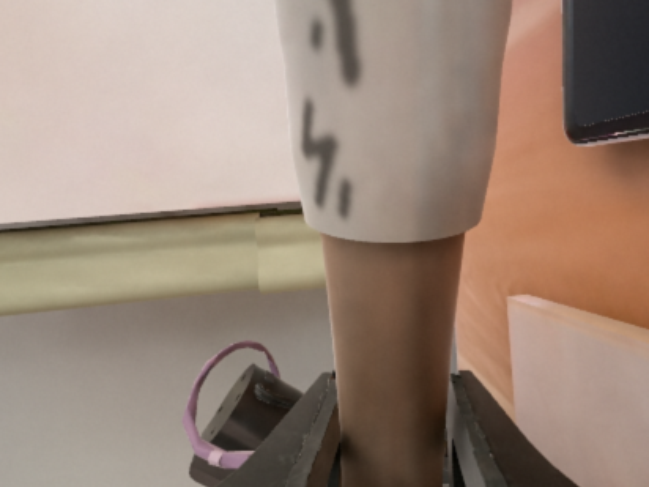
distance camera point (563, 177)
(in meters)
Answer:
0.195
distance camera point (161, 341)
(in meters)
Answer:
1.818
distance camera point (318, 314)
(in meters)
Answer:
1.829
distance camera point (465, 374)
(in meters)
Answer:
0.091
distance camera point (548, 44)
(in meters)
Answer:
0.198
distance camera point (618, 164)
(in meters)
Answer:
0.157
